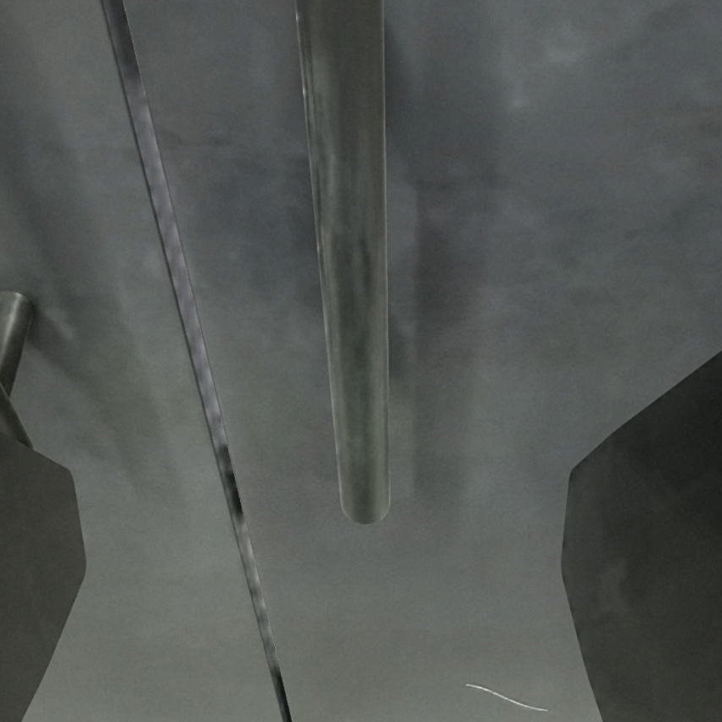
At what distance from the camera does the surface at 455,399 appear?
=> 26.0 cm
nearer the camera? the surface at 589,248 or the surface at 602,667
=> the surface at 602,667
Find the distance between the surface at 310,686 and the surface at 589,248.
=> 27.6 cm
How much extra distance from the camera does the surface at 464,365 have compared with the surface at 53,17?
=> 7.6 cm
